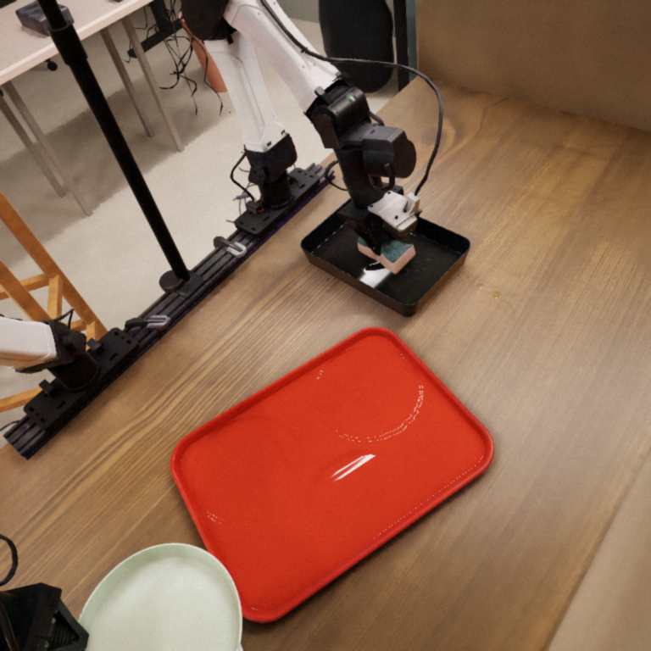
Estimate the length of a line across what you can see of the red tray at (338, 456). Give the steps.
Real span ≈ 40.9 cm
Edge pixels: (205, 546), (439, 379)
Span in pixels = √((439 − 205)² + (546 − 379)²) = 287 px
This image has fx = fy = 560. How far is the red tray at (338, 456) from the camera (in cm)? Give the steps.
Distance from the camera = focal length × real span ÷ span in pixels = 560 × 40.9 ÷ 287 = 79.8 cm
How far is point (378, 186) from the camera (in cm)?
90.6
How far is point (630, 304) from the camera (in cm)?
89.2
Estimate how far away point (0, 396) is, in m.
1.954
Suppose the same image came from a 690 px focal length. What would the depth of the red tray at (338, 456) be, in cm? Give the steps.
Distance from the camera = focal length × real span ÷ span in pixels = 690 × 40.9 ÷ 287 = 98.3 cm
